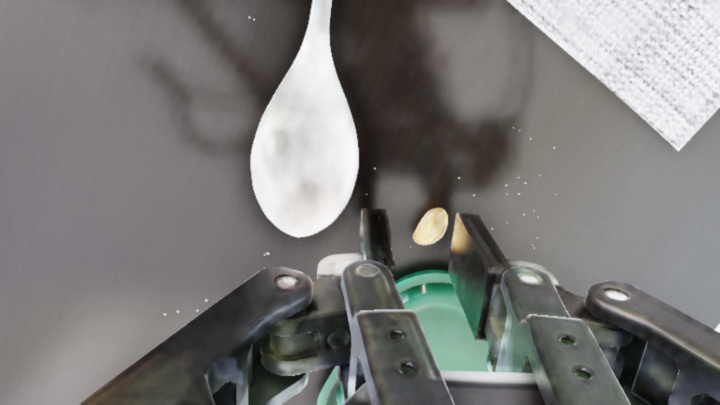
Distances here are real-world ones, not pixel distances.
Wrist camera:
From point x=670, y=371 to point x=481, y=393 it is 52 millimetres.
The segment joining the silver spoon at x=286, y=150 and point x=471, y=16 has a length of 71 millimetres.
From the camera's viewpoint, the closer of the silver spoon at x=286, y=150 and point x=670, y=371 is point x=670, y=371.
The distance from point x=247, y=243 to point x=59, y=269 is 69 millimetres.
